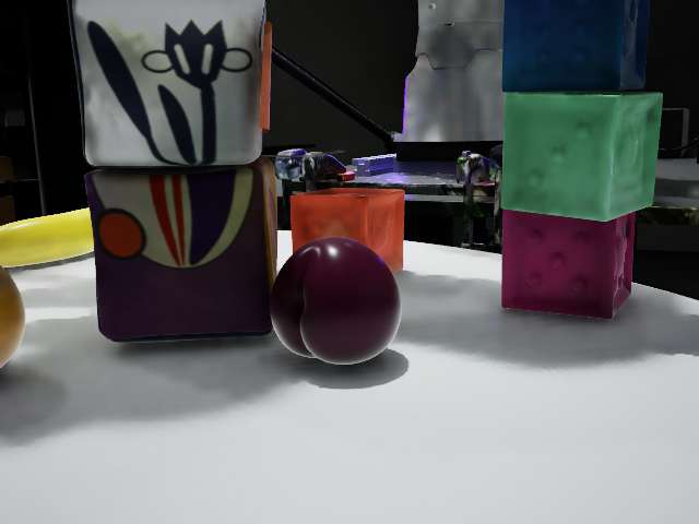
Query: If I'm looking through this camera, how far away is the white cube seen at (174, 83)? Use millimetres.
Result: around 293 mm
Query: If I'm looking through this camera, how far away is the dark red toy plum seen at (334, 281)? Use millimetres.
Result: around 267 mm
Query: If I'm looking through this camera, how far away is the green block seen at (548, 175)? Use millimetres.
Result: around 329 mm
